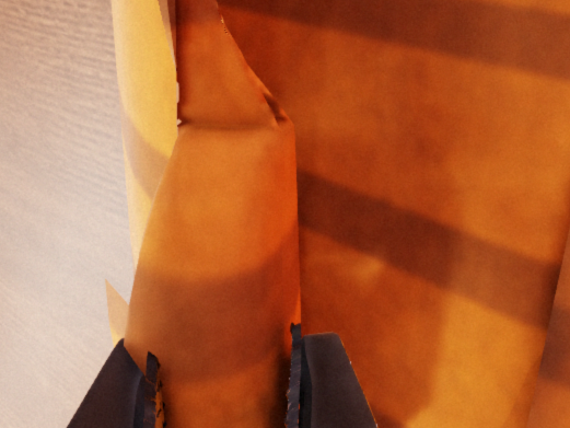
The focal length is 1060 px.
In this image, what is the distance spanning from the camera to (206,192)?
3.53 inches

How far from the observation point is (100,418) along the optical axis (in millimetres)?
80

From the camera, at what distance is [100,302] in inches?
9.82

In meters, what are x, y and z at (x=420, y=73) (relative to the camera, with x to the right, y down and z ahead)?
(0.016, -0.016, 0.123)

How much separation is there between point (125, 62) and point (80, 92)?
9.4 centimetres

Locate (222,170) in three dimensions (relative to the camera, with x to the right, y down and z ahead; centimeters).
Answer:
(-0.5, -0.4, 9.1)

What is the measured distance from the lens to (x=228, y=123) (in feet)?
0.32

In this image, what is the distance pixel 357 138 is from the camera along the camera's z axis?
0.435 feet

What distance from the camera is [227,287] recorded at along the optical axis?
8.7cm

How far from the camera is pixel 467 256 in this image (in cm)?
12.0

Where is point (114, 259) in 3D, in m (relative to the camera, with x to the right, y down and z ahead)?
(-0.038, 0.010, 0.238)

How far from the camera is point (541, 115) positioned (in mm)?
110

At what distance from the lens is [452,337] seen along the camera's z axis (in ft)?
0.40
